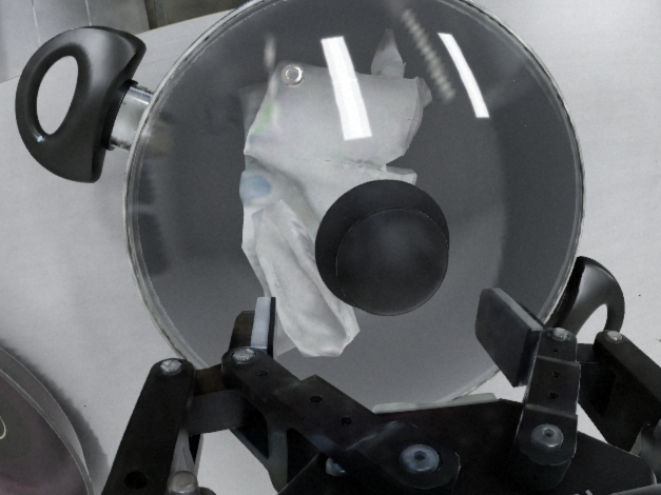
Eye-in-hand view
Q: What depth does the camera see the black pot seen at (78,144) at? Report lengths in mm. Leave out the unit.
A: 186
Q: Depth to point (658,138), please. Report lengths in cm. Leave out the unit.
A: 33.0
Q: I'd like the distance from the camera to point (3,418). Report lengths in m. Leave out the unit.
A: 0.356
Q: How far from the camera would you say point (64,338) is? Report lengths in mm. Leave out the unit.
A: 338
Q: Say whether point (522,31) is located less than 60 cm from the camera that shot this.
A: Yes.
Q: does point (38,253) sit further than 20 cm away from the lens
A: Yes.
